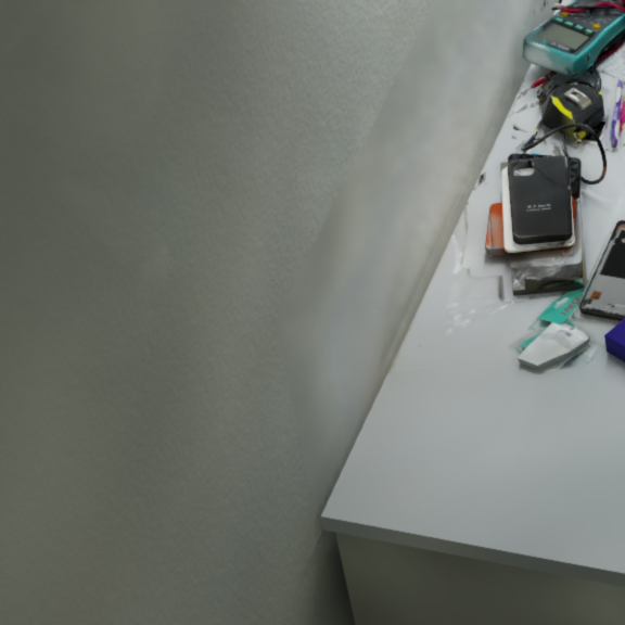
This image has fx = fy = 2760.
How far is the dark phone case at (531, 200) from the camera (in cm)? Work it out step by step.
Physical span ~ 7.8 cm
Edge pixels: (510, 202), (570, 197)
Span in pixels = sqrt((570 - 510)**2 + (202 - 197)**2) = 60 px
Depth = focal length * physical span / span in pixels = 2760 * 7.8 / 60 = 358.8 cm
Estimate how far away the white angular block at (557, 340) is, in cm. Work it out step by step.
Physical span ~ 8.6 cm
Edge pixels: (522, 363), (578, 328)
Span in pixels = sqrt((578 - 522)**2 + (363 - 328)**2) = 66 px
Depth = focal length * physical span / span in pixels = 2760 * 8.6 / 66 = 359.6 cm
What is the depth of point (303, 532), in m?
3.245
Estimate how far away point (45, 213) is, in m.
2.470
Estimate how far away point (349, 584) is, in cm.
337.5
